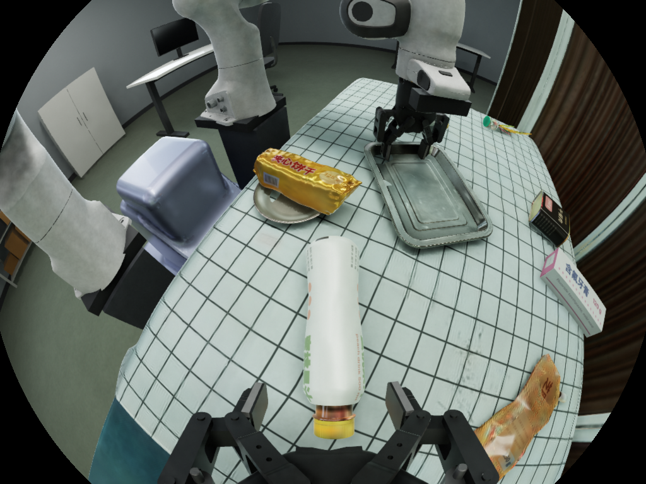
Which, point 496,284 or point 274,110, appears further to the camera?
point 274,110

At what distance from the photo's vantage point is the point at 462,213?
13.40 inches

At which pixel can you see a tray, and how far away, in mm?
(435,186), 373 mm

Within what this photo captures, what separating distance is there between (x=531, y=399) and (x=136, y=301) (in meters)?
0.654

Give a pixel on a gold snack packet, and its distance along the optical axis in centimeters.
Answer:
(306,174), 30.7 centimeters

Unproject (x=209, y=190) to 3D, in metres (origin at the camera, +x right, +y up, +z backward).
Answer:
(-0.276, 0.126, -0.504)

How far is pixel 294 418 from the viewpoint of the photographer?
19.8 cm

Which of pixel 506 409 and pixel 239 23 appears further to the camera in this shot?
pixel 239 23

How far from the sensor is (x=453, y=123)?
0.522 meters

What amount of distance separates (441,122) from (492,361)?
15.33 inches

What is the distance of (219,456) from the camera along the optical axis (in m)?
0.164

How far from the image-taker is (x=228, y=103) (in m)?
0.449

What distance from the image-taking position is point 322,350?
0.622ft

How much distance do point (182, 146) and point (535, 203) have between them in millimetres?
789

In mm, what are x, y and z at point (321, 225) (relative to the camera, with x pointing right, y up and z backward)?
(-2, 24, -333)

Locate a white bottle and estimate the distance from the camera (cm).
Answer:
(328, 325), 20.2 cm

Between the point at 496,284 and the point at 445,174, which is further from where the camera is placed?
the point at 445,174

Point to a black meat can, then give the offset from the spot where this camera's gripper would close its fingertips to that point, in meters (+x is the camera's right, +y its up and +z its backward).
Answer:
(553, 221), offset (0.434, 0.146, -0.137)

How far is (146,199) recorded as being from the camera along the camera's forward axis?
1.167ft

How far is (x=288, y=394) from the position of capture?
0.699ft

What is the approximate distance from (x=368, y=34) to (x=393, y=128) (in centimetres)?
16.9
